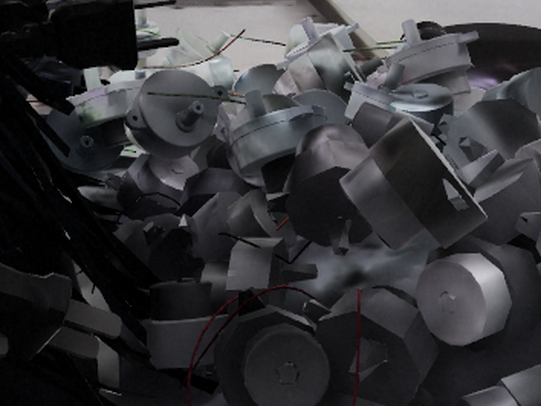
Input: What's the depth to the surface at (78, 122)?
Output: Roughly 39 centimetres
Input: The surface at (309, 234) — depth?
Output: Roughly 29 centimetres
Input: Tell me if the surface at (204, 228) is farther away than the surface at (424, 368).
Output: Yes
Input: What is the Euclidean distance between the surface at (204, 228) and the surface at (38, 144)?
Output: Roughly 7 centimetres
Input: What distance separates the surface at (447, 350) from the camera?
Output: Roughly 27 centimetres
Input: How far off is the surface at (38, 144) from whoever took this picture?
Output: Roughly 27 centimetres
